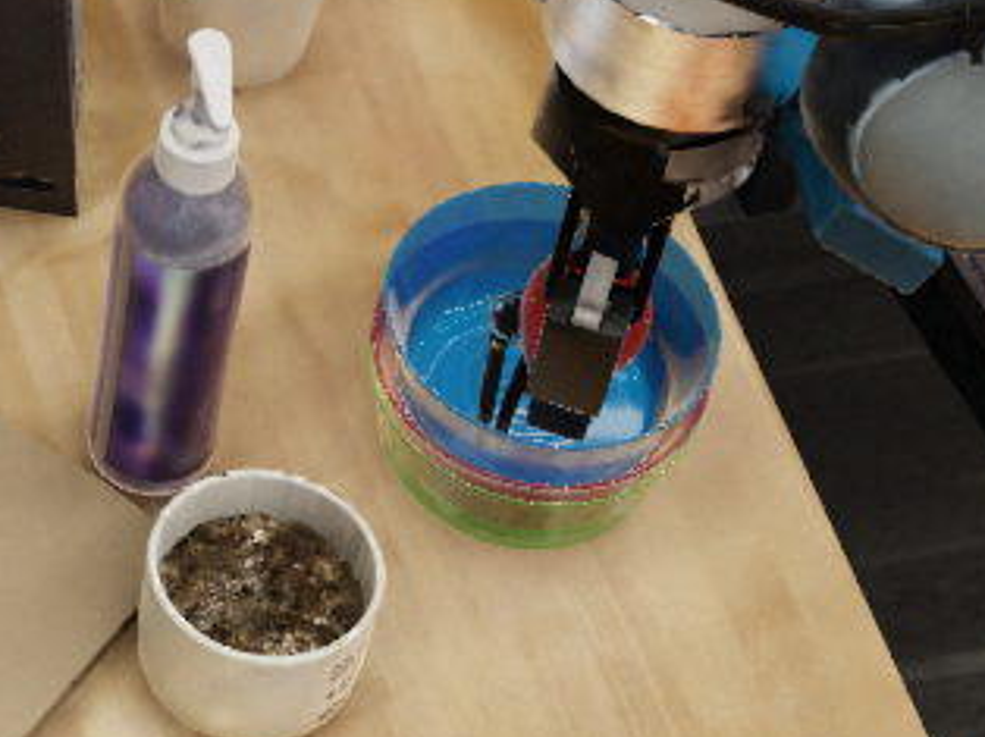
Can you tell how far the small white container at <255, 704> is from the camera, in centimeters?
166 centimetres.
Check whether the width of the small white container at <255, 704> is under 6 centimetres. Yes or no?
No.
